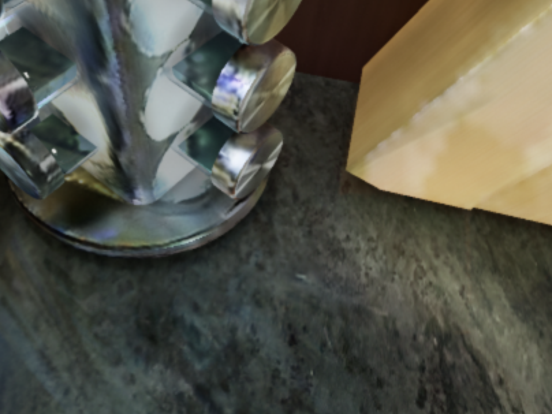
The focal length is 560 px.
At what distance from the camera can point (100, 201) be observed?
1.139ft

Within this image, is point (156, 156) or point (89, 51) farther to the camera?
point (156, 156)

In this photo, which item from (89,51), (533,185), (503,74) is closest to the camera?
(89,51)

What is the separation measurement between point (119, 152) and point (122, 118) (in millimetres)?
30

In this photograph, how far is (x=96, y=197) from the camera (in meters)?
0.348

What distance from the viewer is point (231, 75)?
0.252 m

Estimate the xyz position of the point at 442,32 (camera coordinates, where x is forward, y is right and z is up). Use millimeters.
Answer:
(351, 102, 108)

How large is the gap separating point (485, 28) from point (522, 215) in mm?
147

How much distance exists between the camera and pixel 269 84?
26.5cm

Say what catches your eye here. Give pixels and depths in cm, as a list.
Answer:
- wooden knife block [541,70]: 29.2 cm

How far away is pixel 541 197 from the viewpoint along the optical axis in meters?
0.375

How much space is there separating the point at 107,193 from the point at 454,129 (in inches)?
8.49

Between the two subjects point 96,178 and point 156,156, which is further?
point 96,178

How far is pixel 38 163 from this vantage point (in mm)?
286

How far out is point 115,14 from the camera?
0.230 meters

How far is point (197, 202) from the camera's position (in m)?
0.356

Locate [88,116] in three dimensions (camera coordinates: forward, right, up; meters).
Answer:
(0.300, -0.101, 0.048)

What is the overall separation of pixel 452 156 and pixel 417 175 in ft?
0.096
